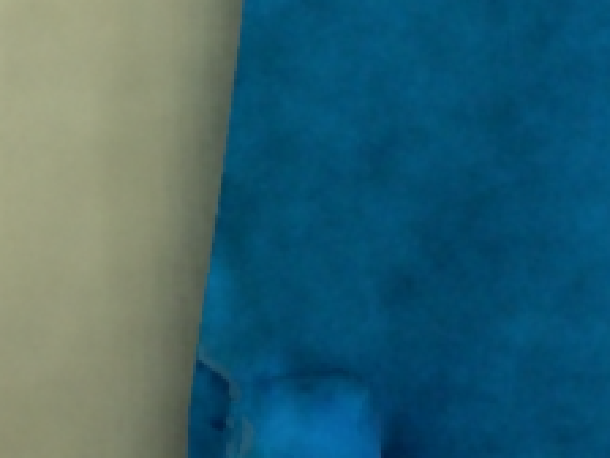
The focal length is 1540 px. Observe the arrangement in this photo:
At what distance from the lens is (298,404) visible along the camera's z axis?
82 millimetres

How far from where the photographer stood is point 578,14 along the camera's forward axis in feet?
0.23

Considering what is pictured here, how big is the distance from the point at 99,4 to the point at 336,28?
0.51 inches

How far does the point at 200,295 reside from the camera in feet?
0.28

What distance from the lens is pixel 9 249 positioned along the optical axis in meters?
0.09

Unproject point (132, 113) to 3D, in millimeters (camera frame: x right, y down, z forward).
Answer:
(-9, -6, 80)

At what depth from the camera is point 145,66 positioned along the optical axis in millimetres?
79

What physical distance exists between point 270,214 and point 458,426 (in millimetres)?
16

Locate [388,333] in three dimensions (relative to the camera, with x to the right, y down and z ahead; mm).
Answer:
(4, 5, 82)

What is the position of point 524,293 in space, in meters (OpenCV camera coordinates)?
(0.011, 0.003, 0.079)

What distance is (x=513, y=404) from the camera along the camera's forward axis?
0.272 feet

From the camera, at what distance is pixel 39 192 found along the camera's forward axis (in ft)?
0.27

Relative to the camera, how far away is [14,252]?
0.281 feet

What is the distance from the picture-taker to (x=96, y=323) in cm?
8.7

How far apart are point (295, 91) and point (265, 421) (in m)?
0.02
